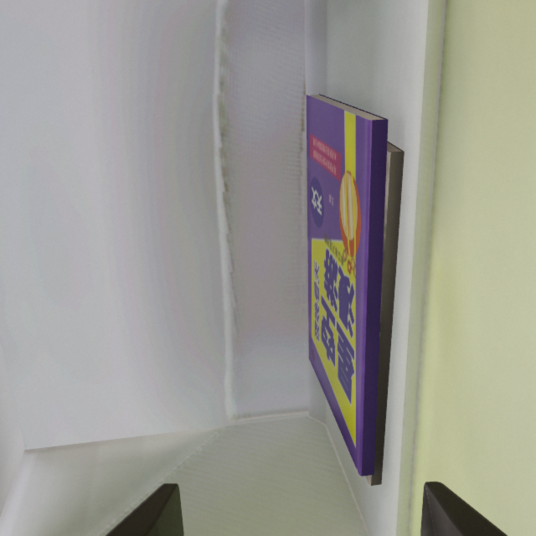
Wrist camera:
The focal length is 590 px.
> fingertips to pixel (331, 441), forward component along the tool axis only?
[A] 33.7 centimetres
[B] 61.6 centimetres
A
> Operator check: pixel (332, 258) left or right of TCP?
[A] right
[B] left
A
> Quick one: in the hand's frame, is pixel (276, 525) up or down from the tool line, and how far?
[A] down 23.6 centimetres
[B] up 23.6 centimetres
A
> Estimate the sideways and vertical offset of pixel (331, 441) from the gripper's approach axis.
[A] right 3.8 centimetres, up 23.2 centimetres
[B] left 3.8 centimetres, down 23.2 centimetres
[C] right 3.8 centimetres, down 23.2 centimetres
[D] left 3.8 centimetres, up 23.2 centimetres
C
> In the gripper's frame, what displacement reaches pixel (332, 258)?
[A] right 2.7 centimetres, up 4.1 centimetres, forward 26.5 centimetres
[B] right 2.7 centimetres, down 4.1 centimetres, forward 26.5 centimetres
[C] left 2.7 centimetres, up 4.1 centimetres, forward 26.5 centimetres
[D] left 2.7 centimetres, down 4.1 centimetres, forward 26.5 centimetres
B
